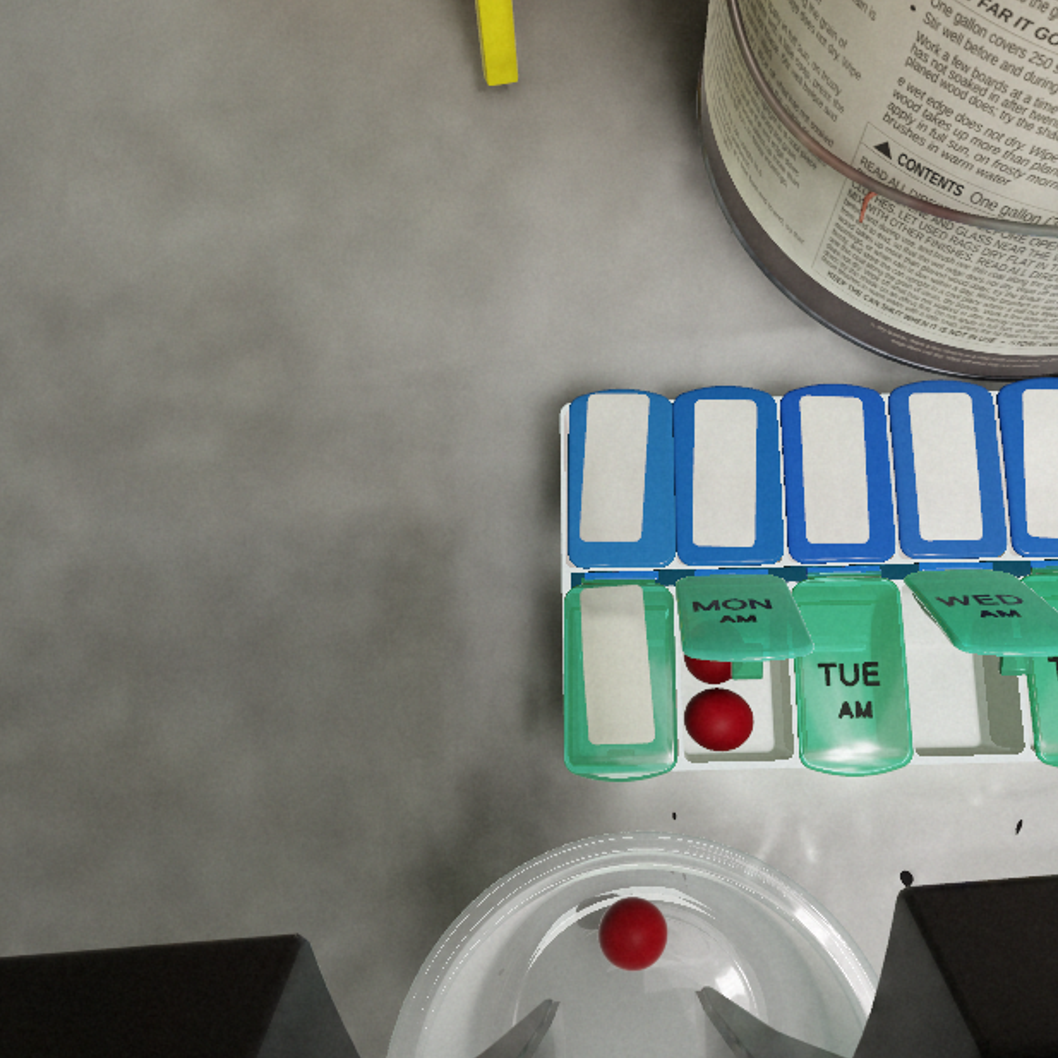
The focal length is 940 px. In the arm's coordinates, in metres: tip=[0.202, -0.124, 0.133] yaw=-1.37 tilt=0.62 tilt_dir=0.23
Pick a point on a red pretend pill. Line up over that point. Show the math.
Red pretend pill: pixel (633, 926)
Where the gripper would land: (632, 921)
Error right in the picture ≈ 0.001 m
Error up in the picture ≈ -0.001 m
Picture right, in the arm's axes = (cos(yaw), sin(yaw)) = (cos(-1.37), sin(-1.37)) = (0.199, -0.980)
Picture up, in the arm's axes = (-sin(yaw), cos(yaw)) = (0.980, 0.199)
Move = error right × picture right + error up × picture up = 0.001 × (0.199, -0.980) + (-0.001) × (0.980, 0.199) = (-0.001, -0.001) m
Target = tip + move = (0.202, -0.124) + (-0.001, -0.001) = (0.201, -0.125) m
Distance to move = √((-0.001)² + (-0.001)²) = 0.001 m
Lined up before the move (within 0.02 m)? 0.001 < 0.02, so yes
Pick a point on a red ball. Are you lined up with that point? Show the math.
Red ball: pixel (724, 714)
Where the gripper would land: (632, 921)
Error right in the picture ≈ 0.025 m
Error up in the picture ≈ 0.044 m
Picture right, in the arm's axes = (cos(yaw), sin(yaw)) = (cos(-1.37), sin(-1.37)) = (0.199, -0.980)
Picture up, in the arm's axes = (-sin(yaw), cos(yaw)) = (0.980, 0.199)
Move = error right × picture right + error up × picture up = 0.025 × (0.199, -0.980) + 0.044 × (0.980, 0.199) = (0.048, -0.016) m
Target = tip + move = (0.202, -0.124) + (0.048, -0.016) = (0.250, -0.140) m
Distance to move = √(0.048² + (-0.016)²) = 0.051 m
Lined up (within 0.02 m)? 0.051 ≥ 0.02, so no
